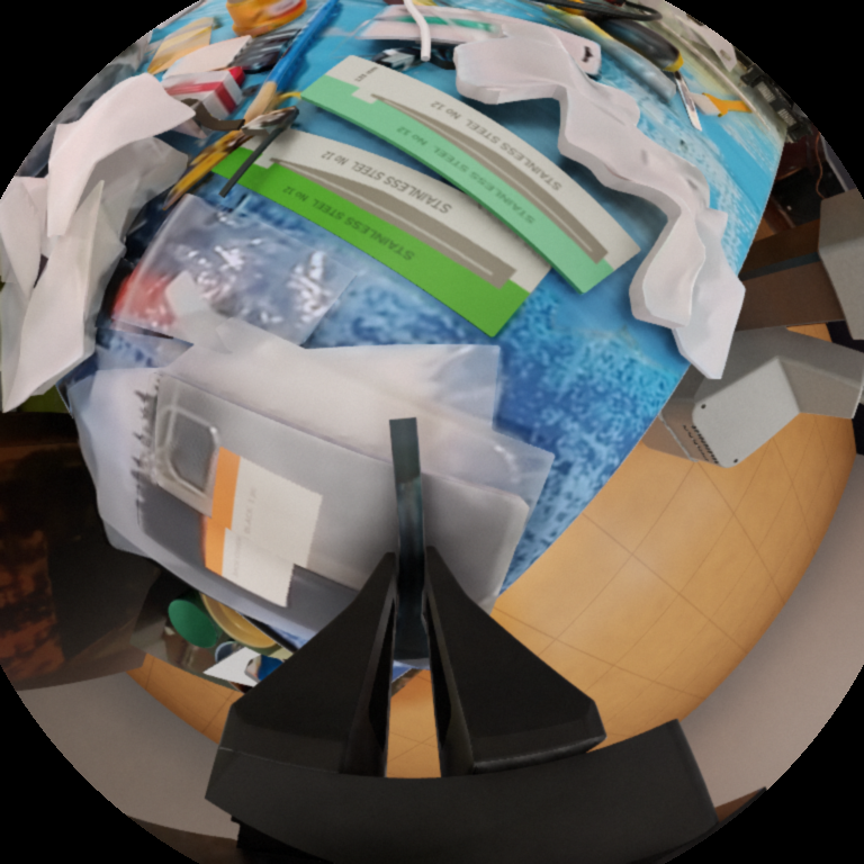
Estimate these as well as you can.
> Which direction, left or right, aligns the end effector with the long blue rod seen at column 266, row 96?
left
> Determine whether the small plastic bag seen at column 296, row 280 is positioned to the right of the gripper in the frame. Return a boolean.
false
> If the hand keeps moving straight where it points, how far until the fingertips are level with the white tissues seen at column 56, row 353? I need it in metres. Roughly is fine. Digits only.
0.03
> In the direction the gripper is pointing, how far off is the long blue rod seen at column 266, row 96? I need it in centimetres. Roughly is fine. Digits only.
8
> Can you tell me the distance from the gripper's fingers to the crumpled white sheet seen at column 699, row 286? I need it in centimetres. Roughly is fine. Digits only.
17
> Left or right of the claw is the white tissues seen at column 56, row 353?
left
